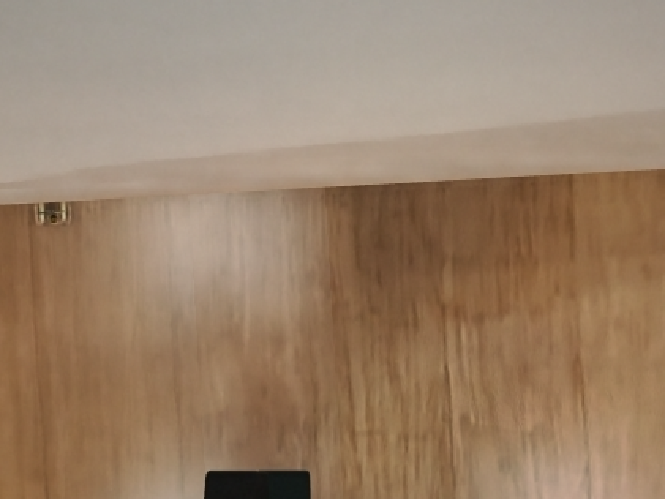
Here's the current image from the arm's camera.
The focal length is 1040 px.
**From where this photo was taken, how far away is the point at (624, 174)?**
1061mm

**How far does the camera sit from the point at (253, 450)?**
1053mm

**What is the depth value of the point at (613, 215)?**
1063mm

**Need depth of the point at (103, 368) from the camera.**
1040mm

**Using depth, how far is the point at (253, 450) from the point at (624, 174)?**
467mm

